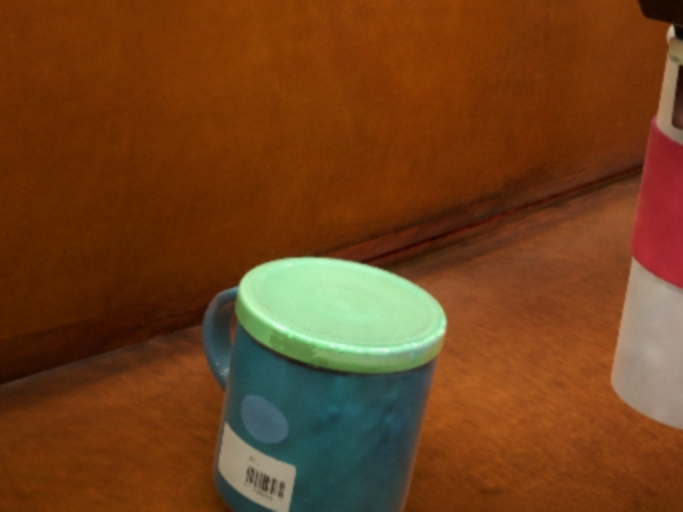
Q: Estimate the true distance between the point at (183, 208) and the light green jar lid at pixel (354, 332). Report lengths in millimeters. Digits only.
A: 173
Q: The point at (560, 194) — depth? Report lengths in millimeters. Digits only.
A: 1052
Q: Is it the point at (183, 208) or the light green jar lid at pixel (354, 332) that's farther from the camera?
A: point at (183, 208)
